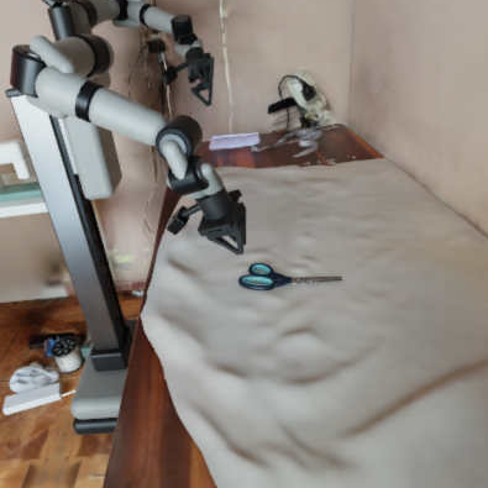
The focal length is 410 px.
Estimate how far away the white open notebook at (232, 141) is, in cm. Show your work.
Real span ≈ 20.5 cm
Opposite edges: (210, 143), (259, 139)
Span in the image = √((259 − 210)² + (143 − 139)²) = 49 px
Distance = focal length × real span / span in the image = 410 × 20.5 / 49 = 171.5 cm
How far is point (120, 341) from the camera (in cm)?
153.0
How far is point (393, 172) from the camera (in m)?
1.252
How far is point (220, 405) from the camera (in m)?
0.603
